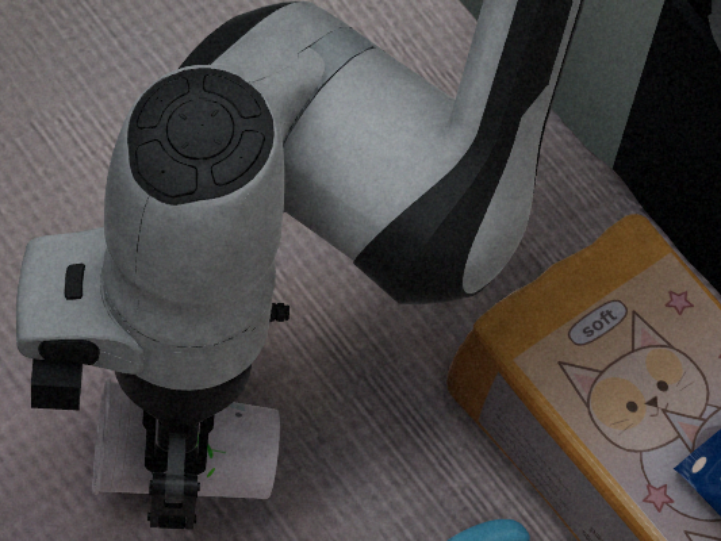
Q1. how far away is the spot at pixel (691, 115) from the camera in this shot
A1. 5.8 feet.

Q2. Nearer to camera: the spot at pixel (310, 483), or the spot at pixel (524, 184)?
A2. The spot at pixel (524, 184).

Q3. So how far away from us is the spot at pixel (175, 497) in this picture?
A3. 4.5 feet.

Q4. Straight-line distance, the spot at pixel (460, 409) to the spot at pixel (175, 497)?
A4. 0.8 feet.

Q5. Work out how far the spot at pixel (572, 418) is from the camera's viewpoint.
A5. 4.8 feet.

